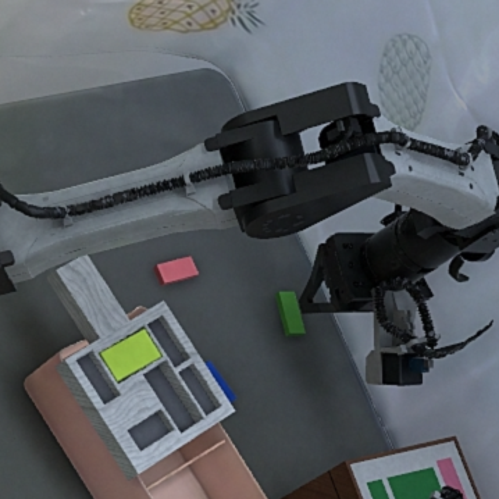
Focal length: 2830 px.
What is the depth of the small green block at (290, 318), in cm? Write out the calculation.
Actual span ≈ 4.4 cm
Edges: (284, 292), (295, 336)
Apparent span = sqrt((295 - 284)^2 + (336 - 292)^2) = 45 px
Depth = focal length * actual span / apparent span = 2830 * 4.4 / 45 = 276.7 cm
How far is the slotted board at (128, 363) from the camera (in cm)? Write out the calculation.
Actual span ≈ 18.5 cm
Edges: (65, 265), (181, 445)
Apparent span = sqrt((181 - 65)^2 + (445 - 265)^2) = 214 px
Depth = focal length * actual span / apparent span = 2830 * 18.5 / 214 = 244.6 cm
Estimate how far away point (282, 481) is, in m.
2.599
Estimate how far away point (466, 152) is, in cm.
237.8
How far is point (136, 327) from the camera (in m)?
2.461
